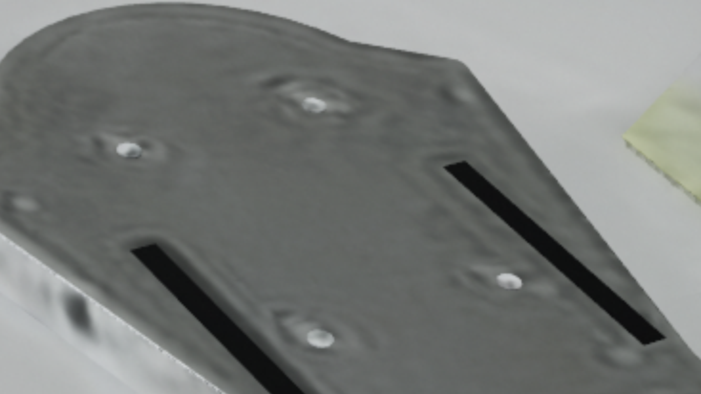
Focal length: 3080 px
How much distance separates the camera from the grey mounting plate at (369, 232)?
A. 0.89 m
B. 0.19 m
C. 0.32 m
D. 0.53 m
A.
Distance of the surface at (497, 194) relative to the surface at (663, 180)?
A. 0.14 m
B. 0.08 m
B.
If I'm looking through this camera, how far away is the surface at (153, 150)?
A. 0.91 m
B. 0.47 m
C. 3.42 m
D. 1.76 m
A.
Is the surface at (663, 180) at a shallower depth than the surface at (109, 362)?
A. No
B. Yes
A.
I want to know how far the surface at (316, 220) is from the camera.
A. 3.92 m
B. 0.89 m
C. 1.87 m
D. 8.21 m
B.
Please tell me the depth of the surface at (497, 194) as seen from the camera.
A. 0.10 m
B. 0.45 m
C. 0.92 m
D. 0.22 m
C.
